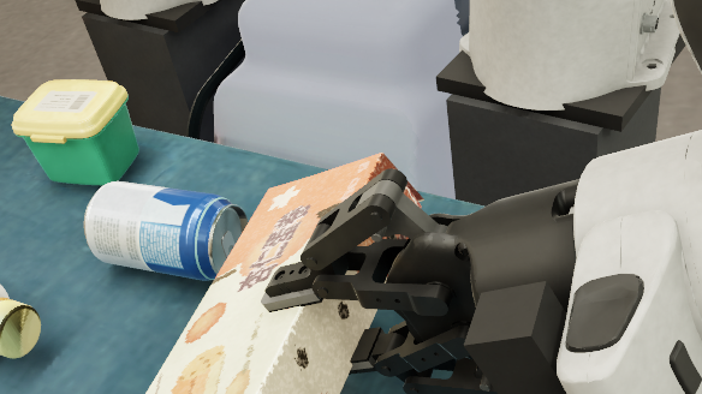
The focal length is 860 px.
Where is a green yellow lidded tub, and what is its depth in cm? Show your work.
Location: (89, 123)
Edges: (13, 132), (134, 132)
Span in the image = 134 - 13 = 121 px
Physical span ≈ 10.2 cm
Depth = focal length × physical span / span in the image = 860 × 10.2 / 121 = 72.5 cm
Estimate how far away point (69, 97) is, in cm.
74.6
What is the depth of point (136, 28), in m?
0.98
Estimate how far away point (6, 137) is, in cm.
86.2
